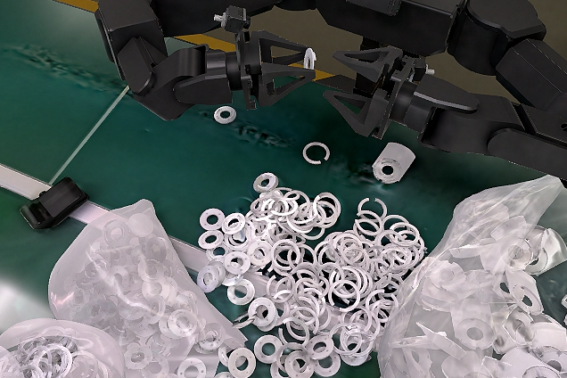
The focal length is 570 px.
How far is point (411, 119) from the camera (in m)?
0.736
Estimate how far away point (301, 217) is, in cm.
100.3
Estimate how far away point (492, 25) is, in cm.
95.8
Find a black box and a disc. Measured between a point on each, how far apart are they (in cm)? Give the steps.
Black box: at (53, 207), depth: about 104.6 cm
Disc: at (234, 254), depth: about 97.2 cm
Gap across the image: about 34.5 cm
Depth gap = 104.6 - 97.2 = 7.4 cm
Straight-line distance = sqrt(gap across the image^2 + depth gap^2) = sqrt(34.5^2 + 7.4^2) = 35.3 cm
